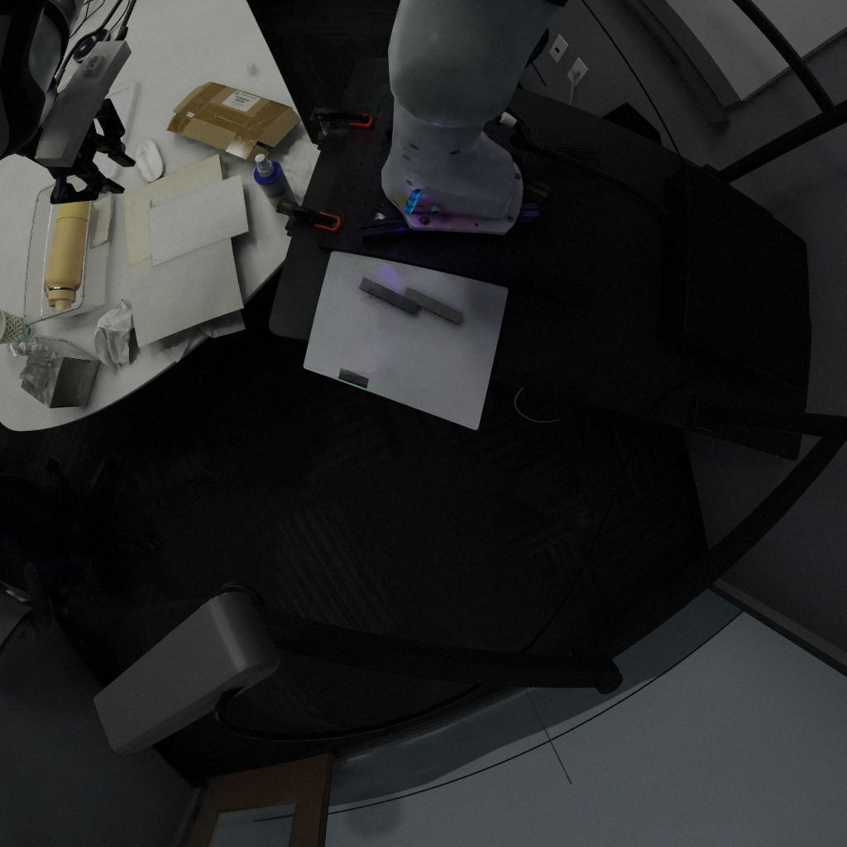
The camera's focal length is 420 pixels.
Would the board near (370, 321) make it through a 160 mm-wide passage?
Options: Yes | No
Answer:
No
Estimate the distance that separates the board near (370, 321) and the tissue box near (59, 382).
Options: 156 mm | 318 mm | 648 mm
Answer:
648 mm
